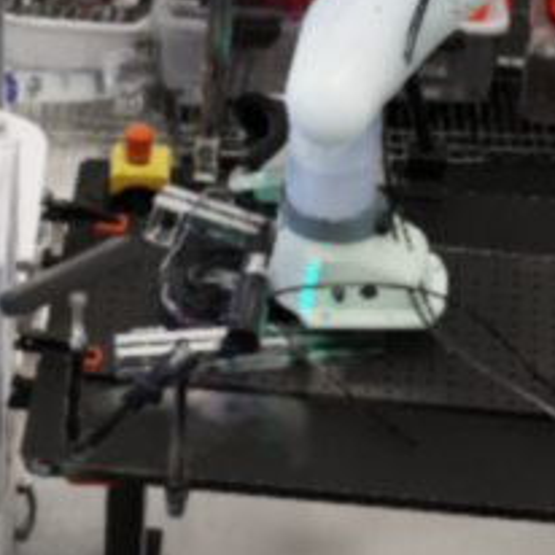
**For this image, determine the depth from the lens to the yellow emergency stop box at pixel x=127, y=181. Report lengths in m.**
4.55 m

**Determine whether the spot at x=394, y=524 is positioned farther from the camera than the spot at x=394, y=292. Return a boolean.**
true

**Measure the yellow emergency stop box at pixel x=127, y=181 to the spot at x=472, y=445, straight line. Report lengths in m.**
0.61 m

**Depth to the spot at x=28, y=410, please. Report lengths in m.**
4.28 m

